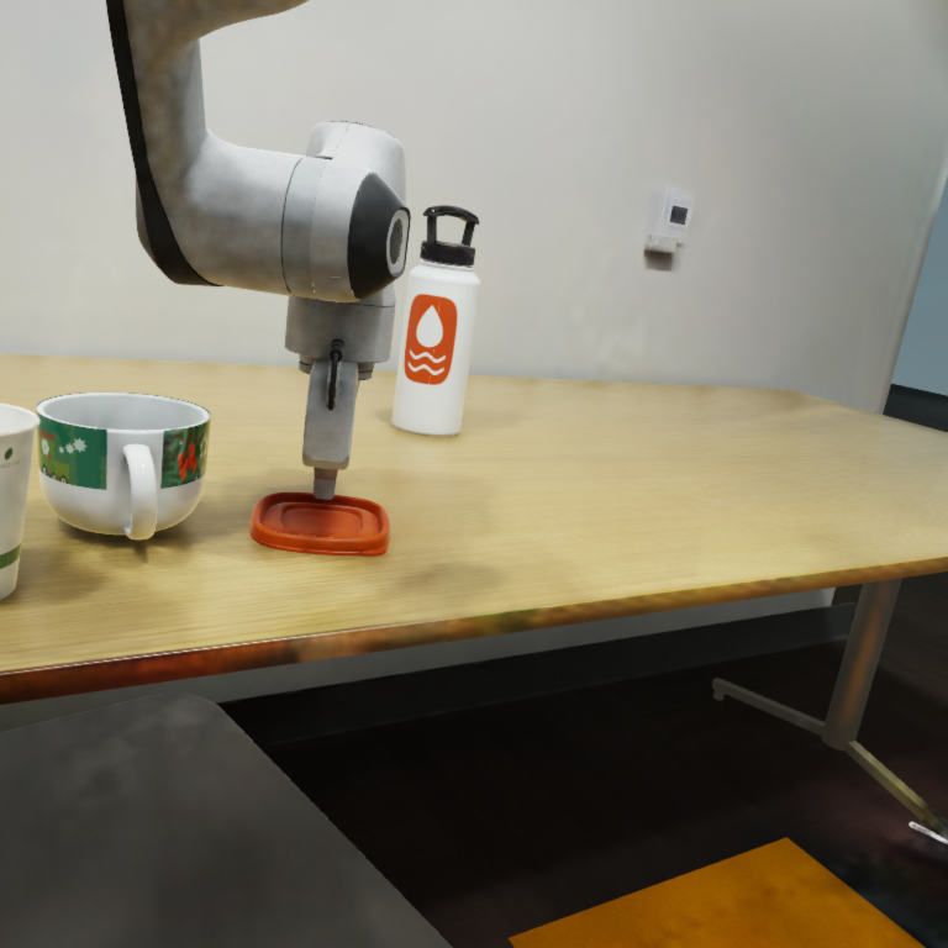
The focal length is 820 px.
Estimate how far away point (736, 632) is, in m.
2.202
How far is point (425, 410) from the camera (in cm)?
103.6
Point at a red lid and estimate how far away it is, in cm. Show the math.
Position in the image: (300, 522)
Edge pixels: (251, 518), (389, 529)
Size in the image = √((389 − 251)² + (529 − 518)²) = 138 px
Physical size ≈ 10.9 cm
Distance = focal length × physical size / size in the image = 820 × 10.9 / 138 = 64.8 cm
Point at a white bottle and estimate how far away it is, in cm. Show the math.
Position in the image: (456, 298)
Edge pixels: (425, 435), (446, 263)
Size in the image = √((446 − 425)² + (435 − 263)²) = 173 px
Physical size ≈ 21.4 cm
Distance = focal length × physical size / size in the image = 820 × 21.4 / 173 = 101.4 cm
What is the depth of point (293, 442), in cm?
93.5
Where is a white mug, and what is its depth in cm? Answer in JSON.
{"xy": [151, 459], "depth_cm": 55.9}
